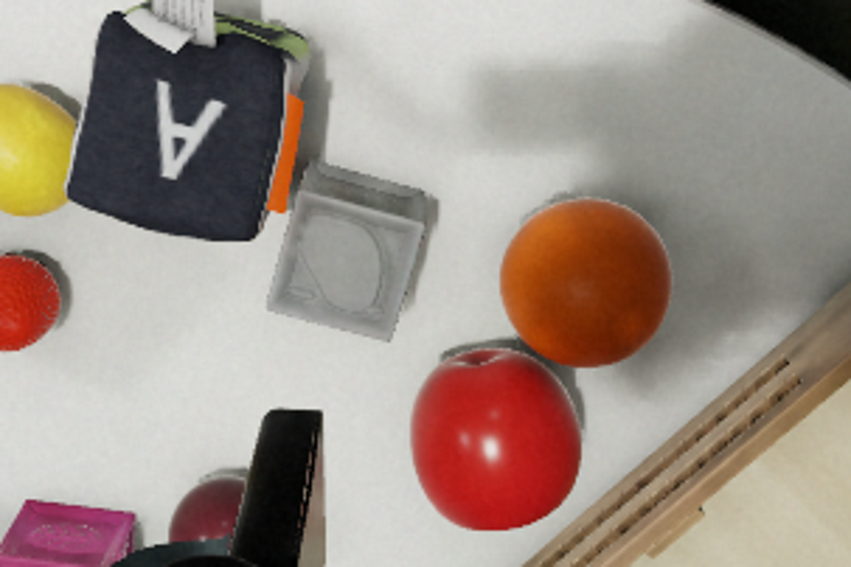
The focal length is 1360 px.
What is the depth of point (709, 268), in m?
0.609
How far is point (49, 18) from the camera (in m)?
0.584
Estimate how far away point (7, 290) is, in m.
0.577
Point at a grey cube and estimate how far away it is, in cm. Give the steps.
Pixel: (352, 251)
Edges: (283, 233), (412, 268)
Size in pixels = √((412 - 283)² + (268 - 233)²) = 134 px
Actual size ≈ 5.4 cm
Distance = focal length · actual size / size in pixels = 1360 · 5.4 / 134 = 54.8 cm
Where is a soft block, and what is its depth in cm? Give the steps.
Pixel: (147, 124)
Edges: (87, 90), (300, 128)
Size in pixels = √((300 - 87)² + (128 - 90)²) = 216 px
Actual size ≈ 8.1 cm
Distance = focal length · actual size / size in pixels = 1360 · 8.1 / 216 = 51.0 cm
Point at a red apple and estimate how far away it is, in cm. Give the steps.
Pixel: (512, 475)
Edges: (495, 348), (495, 530)
Size in pixels = 530 - 348 = 182 px
Actual size ≈ 7.8 cm
Distance = focal length · actual size / size in pixels = 1360 · 7.8 / 182 = 58.3 cm
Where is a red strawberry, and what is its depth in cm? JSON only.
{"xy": [4, 290], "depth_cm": 57.6}
